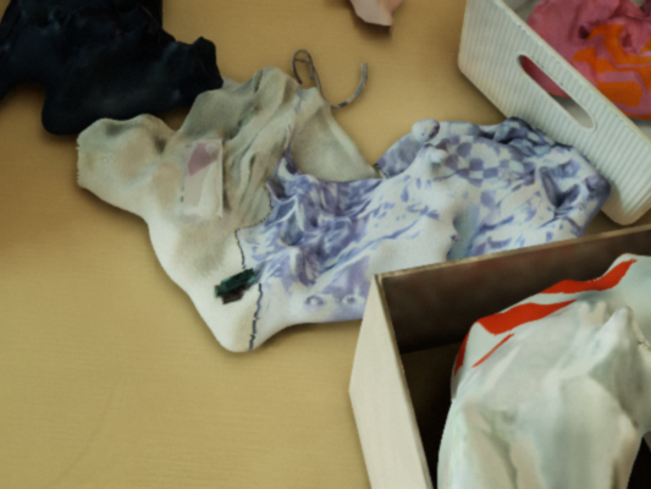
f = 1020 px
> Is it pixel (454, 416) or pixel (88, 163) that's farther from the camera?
Pixel (88, 163).
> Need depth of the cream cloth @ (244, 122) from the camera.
107.0 cm.
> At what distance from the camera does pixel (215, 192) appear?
101.9 cm.
